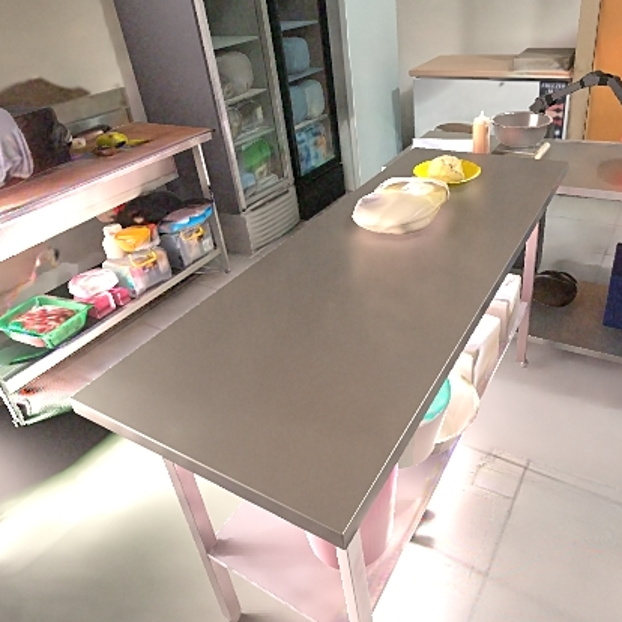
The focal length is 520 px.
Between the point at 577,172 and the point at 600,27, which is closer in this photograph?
the point at 577,172

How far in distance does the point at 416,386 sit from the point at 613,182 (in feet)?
4.338

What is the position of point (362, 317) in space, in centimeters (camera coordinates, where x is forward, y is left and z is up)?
(111.6, -11.3, -1.4)

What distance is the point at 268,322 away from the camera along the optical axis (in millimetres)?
1151

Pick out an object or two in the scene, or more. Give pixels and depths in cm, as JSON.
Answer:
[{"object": "steel mixing bowl", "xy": [511, 134], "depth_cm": 188.9}]

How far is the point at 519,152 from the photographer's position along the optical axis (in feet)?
6.275

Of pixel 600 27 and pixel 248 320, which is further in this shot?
pixel 600 27

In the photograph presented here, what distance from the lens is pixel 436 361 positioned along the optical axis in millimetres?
972

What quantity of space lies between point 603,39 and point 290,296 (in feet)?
9.784

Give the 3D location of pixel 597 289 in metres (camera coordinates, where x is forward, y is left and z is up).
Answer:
(2.389, -1.381, 0.099)

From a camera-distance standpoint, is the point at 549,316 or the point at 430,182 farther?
the point at 549,316

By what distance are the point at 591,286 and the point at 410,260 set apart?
1.589m

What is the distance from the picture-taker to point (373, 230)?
1408 mm

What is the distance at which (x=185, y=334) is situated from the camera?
115.7 cm

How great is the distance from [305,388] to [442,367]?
251mm

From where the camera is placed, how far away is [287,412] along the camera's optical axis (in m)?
0.926

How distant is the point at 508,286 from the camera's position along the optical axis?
178.3cm

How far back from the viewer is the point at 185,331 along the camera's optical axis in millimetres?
1166
